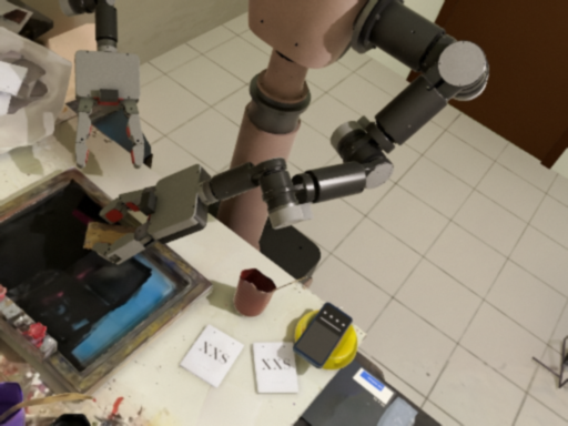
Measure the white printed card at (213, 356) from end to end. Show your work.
Physical size ~ 8.7 cm
Edge pixels: (194, 344), (229, 367)
Apparent size = sqrt((229 - 194)**2 + (367 - 344)**2) = 42 px
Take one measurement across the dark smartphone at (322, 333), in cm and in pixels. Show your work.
Physical size ~ 7.2 cm
Edge pixels: (309, 324), (337, 343)
Apparent size = sqrt((337 - 309)**2 + (343 - 324)**2) = 34 px
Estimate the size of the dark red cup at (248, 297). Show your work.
Physical size ~ 10.4 cm
Edge pixels: (241, 313), (262, 272)
Apparent size = sqrt((262 - 241)**2 + (313 - 272)**2) = 46 px
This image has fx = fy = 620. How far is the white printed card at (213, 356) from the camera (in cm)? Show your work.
Depth = focal length * physical size / apparent size = 620 * 8.7 / 42 = 128.4 cm
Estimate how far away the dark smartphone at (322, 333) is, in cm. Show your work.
Depth = focal length * physical size / apparent size = 620 * 7.2 / 34 = 131.3 cm
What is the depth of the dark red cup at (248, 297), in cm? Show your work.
Depth = focal length * physical size / apparent size = 620 * 10.4 / 46 = 140.2 cm
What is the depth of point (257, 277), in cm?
135.9
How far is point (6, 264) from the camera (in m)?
1.30
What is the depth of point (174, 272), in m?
1.36
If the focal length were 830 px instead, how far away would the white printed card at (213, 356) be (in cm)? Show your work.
Depth = focal length * physical size / apparent size = 830 * 8.7 / 42 = 171.9 cm
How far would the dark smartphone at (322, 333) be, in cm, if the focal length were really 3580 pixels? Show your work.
Depth = focal length * physical size / apparent size = 3580 * 7.2 / 34 = 758.1 cm
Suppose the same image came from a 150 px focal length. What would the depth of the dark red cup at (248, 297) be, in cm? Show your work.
Depth = focal length * physical size / apparent size = 150 * 10.4 / 46 = 33.9 cm
